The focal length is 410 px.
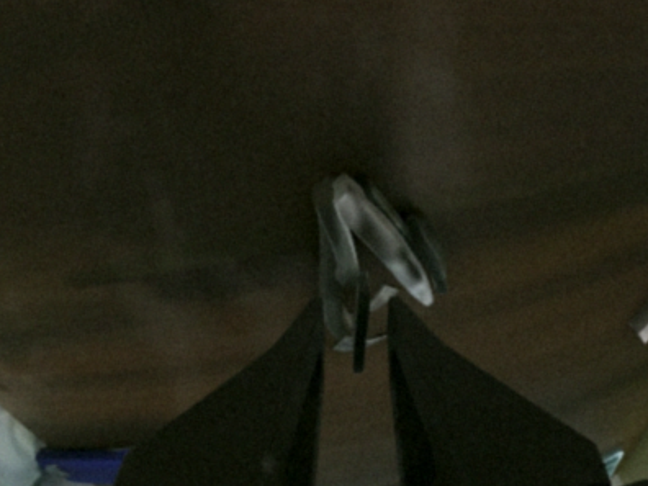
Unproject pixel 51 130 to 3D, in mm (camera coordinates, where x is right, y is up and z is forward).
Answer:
(-86, 34, 104)

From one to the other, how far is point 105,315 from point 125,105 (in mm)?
84

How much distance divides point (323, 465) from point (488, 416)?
0.652ft

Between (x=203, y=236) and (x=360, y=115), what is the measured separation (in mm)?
64

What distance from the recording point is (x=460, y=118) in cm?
11.7

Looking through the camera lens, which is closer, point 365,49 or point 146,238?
point 365,49

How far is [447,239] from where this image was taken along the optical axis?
0.140 m

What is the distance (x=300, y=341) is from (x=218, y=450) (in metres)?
0.038

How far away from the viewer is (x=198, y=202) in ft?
0.405

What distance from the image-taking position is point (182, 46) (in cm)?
9.8

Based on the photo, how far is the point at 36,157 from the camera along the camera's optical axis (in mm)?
108

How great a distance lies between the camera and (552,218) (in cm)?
14.1

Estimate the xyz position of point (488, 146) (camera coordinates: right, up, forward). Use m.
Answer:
(0.054, 0.031, 0.123)

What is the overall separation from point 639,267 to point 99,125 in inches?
9.53

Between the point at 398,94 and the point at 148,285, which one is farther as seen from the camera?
the point at 148,285

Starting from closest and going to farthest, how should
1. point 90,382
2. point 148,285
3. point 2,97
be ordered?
point 2,97 → point 148,285 → point 90,382

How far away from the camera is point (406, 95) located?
11.2cm

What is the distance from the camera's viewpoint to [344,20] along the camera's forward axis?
9.9cm

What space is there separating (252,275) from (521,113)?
0.107m

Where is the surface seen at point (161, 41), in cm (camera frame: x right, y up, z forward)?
(-4.6, 5.5, 9.7)

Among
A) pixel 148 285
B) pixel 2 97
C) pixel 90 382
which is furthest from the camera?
pixel 90 382

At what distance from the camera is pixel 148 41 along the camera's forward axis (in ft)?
0.315

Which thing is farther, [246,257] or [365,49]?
[246,257]
